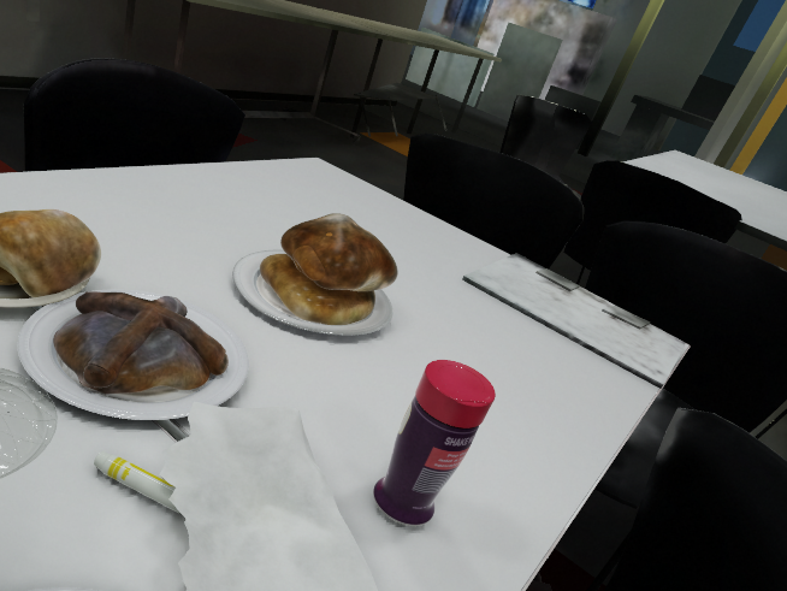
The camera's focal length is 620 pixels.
how long the brown bread near x=140, y=330 is (cm)? Roughly is fine. Write numbers in words.
Thirteen centimetres

